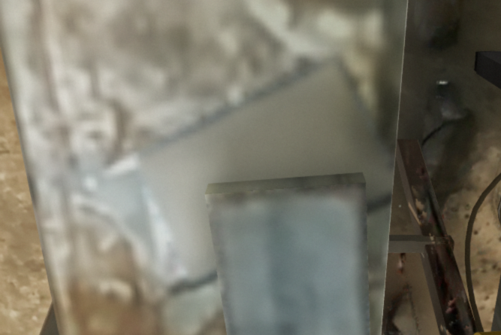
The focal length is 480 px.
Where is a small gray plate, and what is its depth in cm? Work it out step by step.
Location: (288, 320)
Endpoints: (218, 282), (368, 278)
Span in the image = sqrt((368 - 218)^2 + (282 - 278)^2) = 150 px
Actual span ≈ 3.1 cm
Distance from the camera = focal length * actual span / span in the image = 480 * 3.1 / 150 = 9.9 cm
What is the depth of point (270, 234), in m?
0.096
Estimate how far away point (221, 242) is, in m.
0.097
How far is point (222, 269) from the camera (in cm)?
9.9
